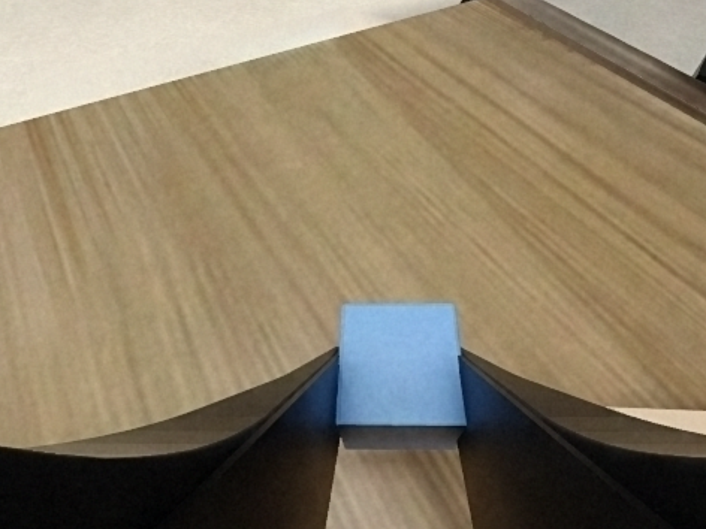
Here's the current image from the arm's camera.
Q: Estimate how far from the lens the blue cube located at column 409, row 383 is. No need to be exact. Tell me briefly.
A: It's roughly 0.09 m from the lens.
Q: Estimate how far from the lens the spot at pixel column 640, row 463 is. No need to be exact. Tell me briefly.
A: It's roughly 0.03 m from the lens.
Q: Estimate how far from the lens the spot at pixel column 298, row 375 is. No need to be exact. Tell me briefly.
A: It's roughly 0.08 m from the lens.
Q: Estimate how far from the lens the spot at pixel column 353, row 386 is. No need to be exact. Tell me briefly.
A: It's roughly 0.09 m from the lens.
Q: Estimate how far from the lens the spot at pixel column 436, row 416 is. No need to be exact. Tell me briefly.
A: It's roughly 0.09 m from the lens.
Q: Estimate how far from the lens the spot at pixel column 364, row 351 is. No need to be exact. Tell me briefly.
A: It's roughly 0.10 m from the lens.
Q: Please tell me the depth of the spot at pixel column 78, row 526 as seen from the camera. No need to be exact. Tell me briefly.
A: About 0.02 m from the camera.
Q: What distance is there between the blue cube located at column 409, row 383 and the spot at pixel column 688, row 474? No need to be exact. Tell me briefly.
A: ~0.07 m
